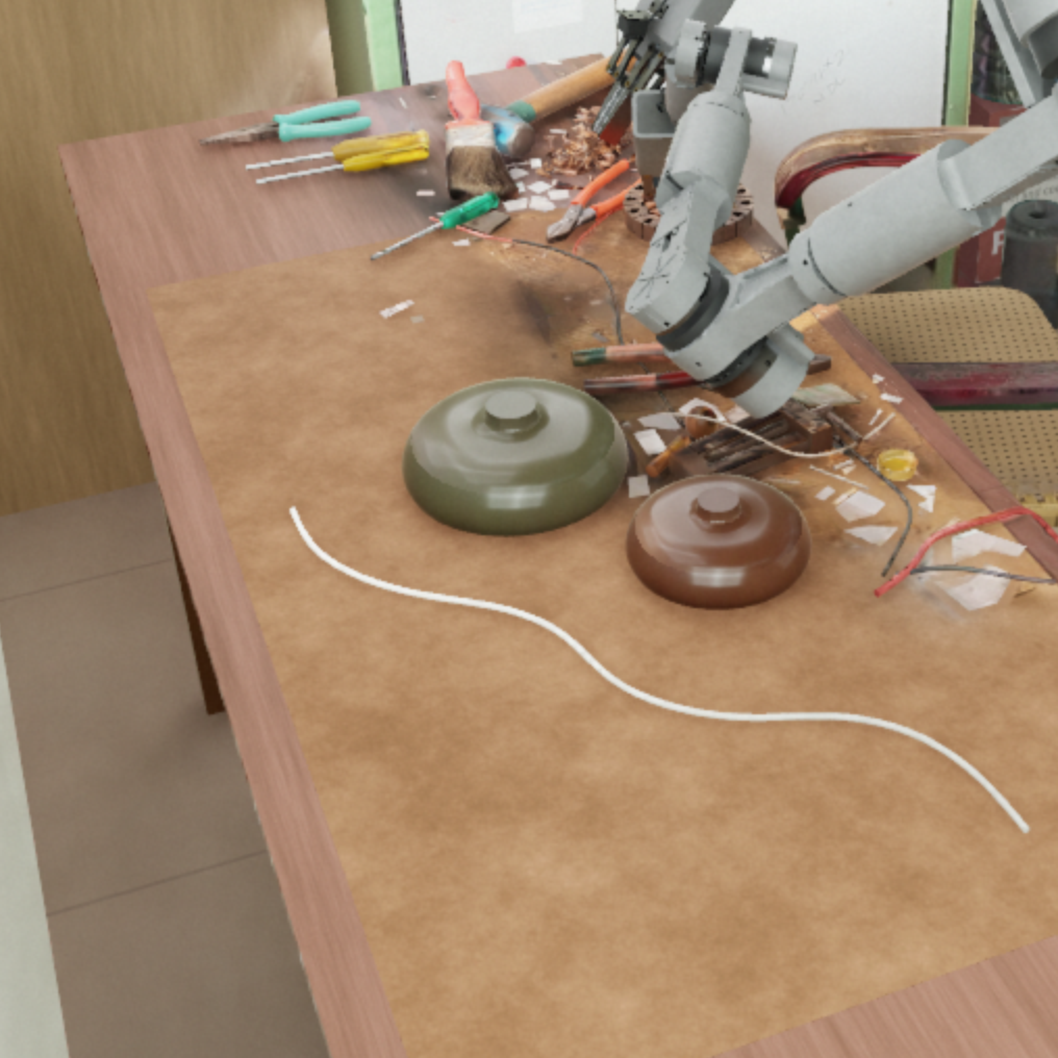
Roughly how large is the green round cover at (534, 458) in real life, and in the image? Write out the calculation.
Actual span: about 17.7 cm
Edge pixels: (401, 458), (628, 458)
Span in the image = 628 - 401 = 227 px
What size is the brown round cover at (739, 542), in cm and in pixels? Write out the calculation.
Actual span: about 13.8 cm
Edge pixels: (625, 542), (812, 542)
Span in the image = 812 - 625 = 187 px
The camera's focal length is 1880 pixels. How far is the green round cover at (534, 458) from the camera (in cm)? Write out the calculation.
Distance = focal length * actual span / span in the image = 1880 * 17.7 / 227 = 146.6 cm
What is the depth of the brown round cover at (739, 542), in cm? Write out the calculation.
Distance = focal length * actual span / span in the image = 1880 * 13.8 / 187 = 138.7 cm
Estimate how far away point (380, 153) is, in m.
1.955
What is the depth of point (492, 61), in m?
2.571
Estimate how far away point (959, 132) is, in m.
2.204
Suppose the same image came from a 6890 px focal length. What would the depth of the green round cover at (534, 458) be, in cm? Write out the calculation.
Distance = focal length * actual span / span in the image = 6890 * 17.7 / 227 = 537.2 cm
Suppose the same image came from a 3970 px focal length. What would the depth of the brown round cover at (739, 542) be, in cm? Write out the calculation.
Distance = focal length * actual span / span in the image = 3970 * 13.8 / 187 = 293.0 cm
